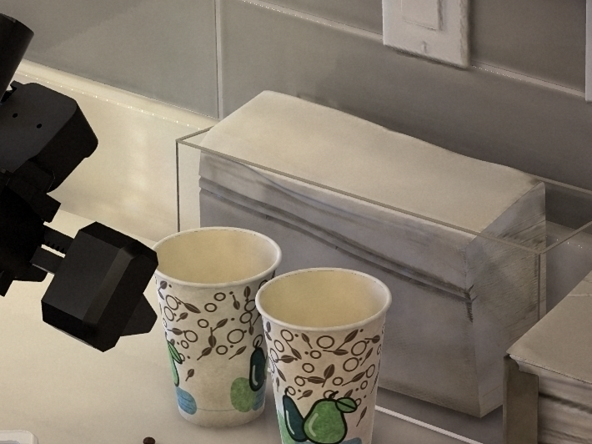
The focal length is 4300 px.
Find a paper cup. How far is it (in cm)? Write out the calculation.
Position in the image: (338, 363)
Edges: (269, 361), (380, 361)
Size in the image = 380 - 269 = 111 px
Real size: about 7.2 cm
Distance = focal length * real size / size in the image = 4300 * 7.2 / 111 = 278.9 cm
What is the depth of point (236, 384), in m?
2.874
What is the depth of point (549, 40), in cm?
286.1
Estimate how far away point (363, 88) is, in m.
2.988
